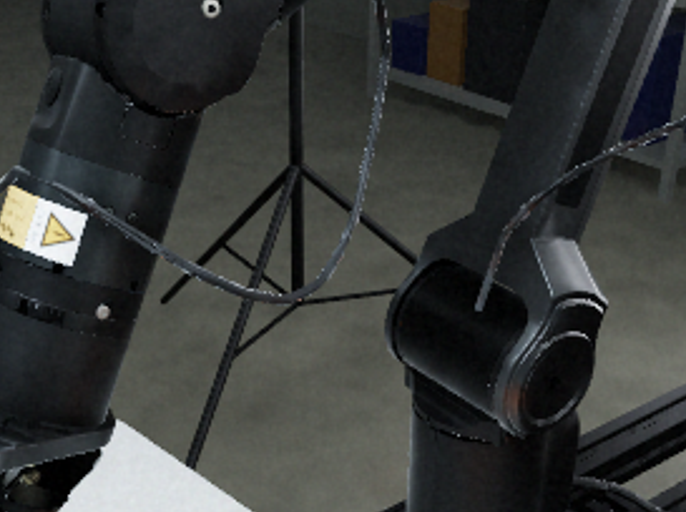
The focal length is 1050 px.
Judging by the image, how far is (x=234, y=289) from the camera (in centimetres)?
34.7

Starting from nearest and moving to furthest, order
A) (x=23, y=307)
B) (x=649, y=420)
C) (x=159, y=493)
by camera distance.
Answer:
(x=23, y=307)
(x=159, y=493)
(x=649, y=420)

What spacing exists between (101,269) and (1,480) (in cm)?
7.8

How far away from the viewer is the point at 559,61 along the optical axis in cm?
50.6

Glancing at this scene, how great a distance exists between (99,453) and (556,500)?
0.290 metres

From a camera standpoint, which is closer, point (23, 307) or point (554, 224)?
point (23, 307)

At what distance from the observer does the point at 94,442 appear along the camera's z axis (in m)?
0.362

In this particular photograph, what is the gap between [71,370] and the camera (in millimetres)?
352

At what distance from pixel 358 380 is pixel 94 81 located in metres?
1.892

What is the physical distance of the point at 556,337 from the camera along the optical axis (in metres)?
0.497

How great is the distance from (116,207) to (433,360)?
9.11 inches

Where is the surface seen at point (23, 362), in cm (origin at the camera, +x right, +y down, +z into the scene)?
(-10.8, 3.6, 34.7)

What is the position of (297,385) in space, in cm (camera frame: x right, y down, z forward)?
(-9.4, 27.1, 218.4)

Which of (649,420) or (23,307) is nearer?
(23,307)

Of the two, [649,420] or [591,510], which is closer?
[591,510]

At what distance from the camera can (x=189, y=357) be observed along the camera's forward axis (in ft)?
7.478

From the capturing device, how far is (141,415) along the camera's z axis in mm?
2071

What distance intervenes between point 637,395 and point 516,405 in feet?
5.784

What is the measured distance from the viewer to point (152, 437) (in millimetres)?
2001

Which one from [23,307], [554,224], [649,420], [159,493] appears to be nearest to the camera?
[23,307]

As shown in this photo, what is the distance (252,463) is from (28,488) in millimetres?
1615

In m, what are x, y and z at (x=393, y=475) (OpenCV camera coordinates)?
(0.092, 0.402, 1.909)

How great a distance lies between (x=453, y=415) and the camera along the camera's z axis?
534mm
